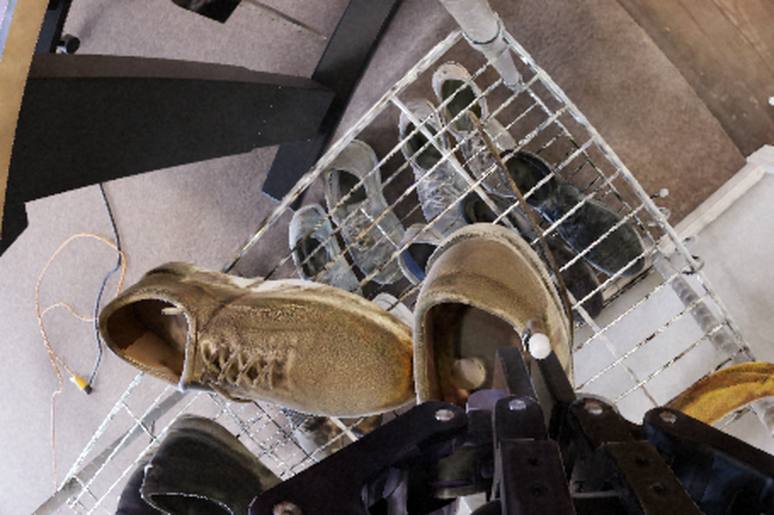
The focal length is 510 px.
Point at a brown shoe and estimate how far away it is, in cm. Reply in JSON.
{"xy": [337, 352], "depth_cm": 36.5}
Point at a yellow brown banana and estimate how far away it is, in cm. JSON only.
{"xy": [715, 400], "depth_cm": 32.8}
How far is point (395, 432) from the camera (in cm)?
10.9
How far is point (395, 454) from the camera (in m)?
0.10
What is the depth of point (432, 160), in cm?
90.8
